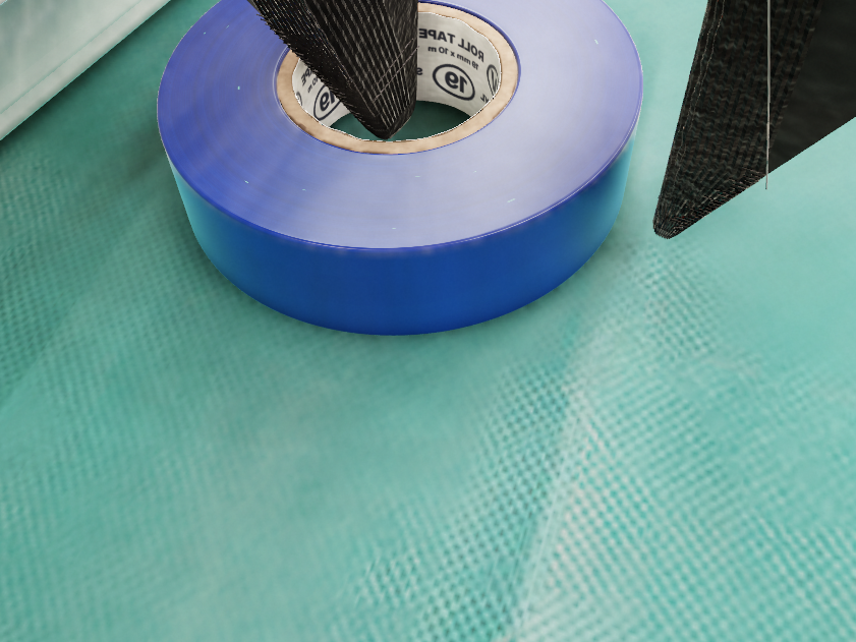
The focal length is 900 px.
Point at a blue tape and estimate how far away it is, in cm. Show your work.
Position in the image: (229, 128)
Opposite edges: (183, 203), (643, 81)
Size in the image = sqrt((643 - 183)**2 + (203 - 81)**2) = 476 px
Actual size ~ 7.0 cm
Depth = focal length * actual size / size in the image = 900 * 7.0 / 476 = 13.2 cm
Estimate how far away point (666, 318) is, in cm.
13.2
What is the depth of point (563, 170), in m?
0.124
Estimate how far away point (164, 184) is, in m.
0.156
